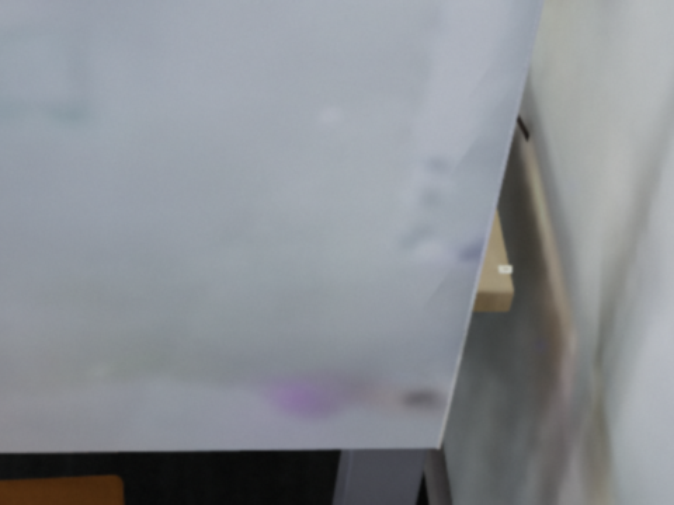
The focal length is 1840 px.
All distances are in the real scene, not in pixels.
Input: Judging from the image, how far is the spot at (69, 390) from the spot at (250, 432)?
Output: 17 centimeters
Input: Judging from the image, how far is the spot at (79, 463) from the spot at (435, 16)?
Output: 125 centimeters
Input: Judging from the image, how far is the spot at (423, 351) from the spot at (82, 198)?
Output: 35 centimeters
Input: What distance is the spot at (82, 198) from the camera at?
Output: 142 centimeters
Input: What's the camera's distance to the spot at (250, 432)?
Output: 165 centimeters
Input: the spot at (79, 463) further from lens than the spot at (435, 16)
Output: Yes
